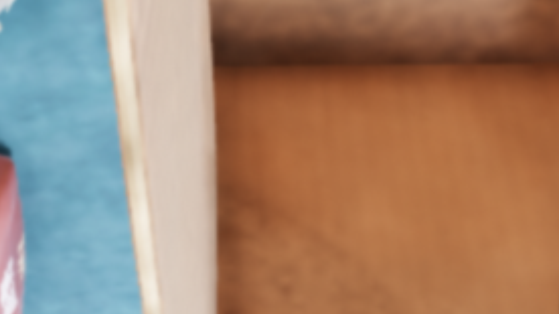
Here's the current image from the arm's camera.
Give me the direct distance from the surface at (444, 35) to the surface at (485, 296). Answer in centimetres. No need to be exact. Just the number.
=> 8
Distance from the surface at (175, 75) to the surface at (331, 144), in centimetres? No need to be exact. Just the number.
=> 14
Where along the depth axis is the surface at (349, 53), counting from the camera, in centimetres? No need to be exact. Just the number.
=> 34
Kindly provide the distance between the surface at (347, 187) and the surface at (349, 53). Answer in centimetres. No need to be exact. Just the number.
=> 5
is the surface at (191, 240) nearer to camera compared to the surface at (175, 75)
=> No
